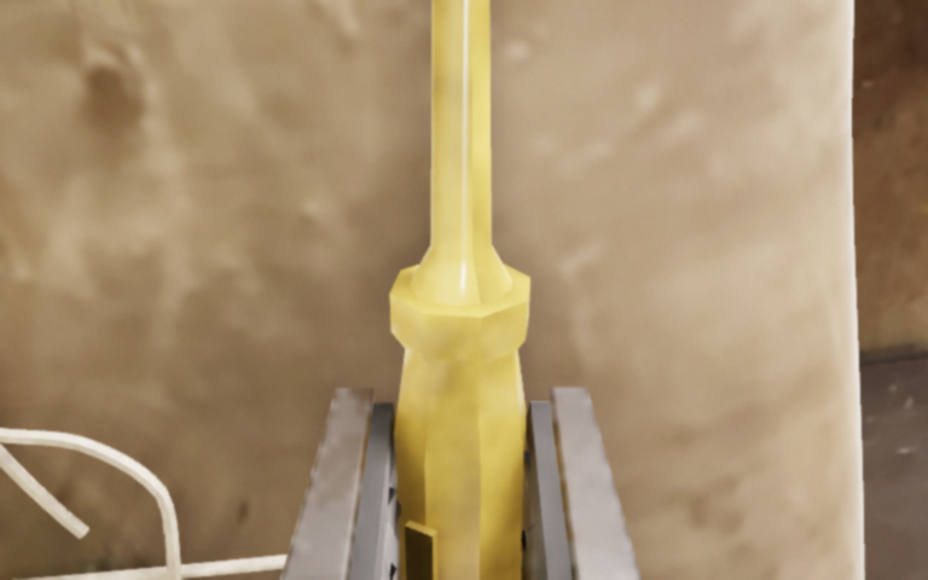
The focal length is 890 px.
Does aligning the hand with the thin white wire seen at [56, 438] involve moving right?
No
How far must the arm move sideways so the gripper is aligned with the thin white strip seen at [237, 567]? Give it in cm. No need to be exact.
3 centimetres left
